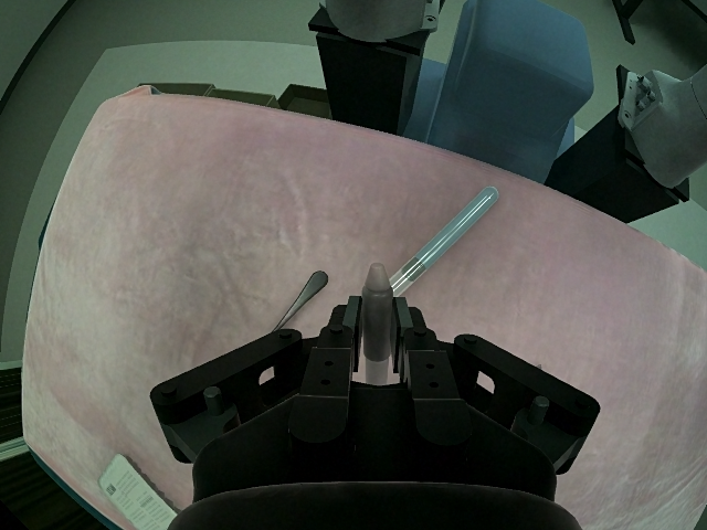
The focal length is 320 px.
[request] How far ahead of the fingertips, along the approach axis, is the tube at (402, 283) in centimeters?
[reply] About 16 cm.
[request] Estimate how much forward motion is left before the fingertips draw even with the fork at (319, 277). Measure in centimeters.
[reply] About 18 cm.
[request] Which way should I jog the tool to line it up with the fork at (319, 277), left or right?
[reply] Left.
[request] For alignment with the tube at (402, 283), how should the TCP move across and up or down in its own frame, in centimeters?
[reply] 3 cm to the right, 3 cm down.
